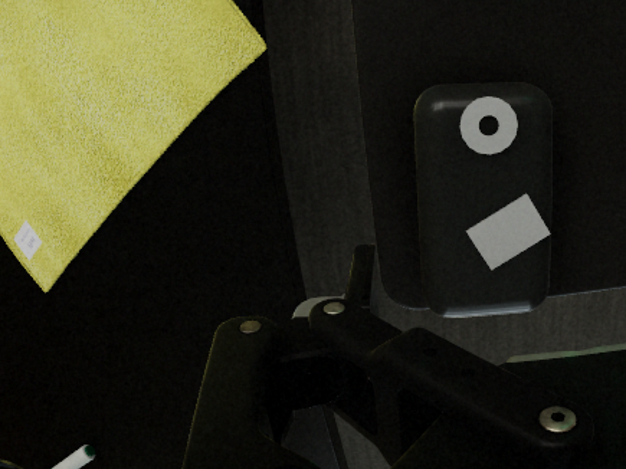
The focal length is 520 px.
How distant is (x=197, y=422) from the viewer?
0.283 ft

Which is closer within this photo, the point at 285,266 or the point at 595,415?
the point at 595,415

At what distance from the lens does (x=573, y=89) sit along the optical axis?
0.199 m

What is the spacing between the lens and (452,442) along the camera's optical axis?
0.254ft

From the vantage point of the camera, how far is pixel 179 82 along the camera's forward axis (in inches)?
14.01

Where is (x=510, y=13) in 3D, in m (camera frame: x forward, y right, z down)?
(0.193, 0.082, -0.094)

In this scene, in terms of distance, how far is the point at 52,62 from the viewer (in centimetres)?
37.1

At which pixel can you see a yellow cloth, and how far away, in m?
(76,23), 0.357 m

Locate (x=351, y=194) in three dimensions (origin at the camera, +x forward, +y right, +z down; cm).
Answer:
(112.7, 8.5, -8.7)

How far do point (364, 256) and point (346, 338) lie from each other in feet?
0.147

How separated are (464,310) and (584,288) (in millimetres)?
73

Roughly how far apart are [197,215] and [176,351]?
0.424ft

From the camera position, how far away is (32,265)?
17.26 inches

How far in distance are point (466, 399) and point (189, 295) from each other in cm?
35.9

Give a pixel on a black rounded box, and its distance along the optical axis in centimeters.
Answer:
[472,222], 19.3 centimeters

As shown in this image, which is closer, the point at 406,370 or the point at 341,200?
the point at 406,370

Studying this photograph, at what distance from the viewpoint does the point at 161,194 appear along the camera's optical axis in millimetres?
389

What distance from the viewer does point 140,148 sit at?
0.378 m

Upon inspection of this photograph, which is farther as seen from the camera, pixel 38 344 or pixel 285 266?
pixel 38 344
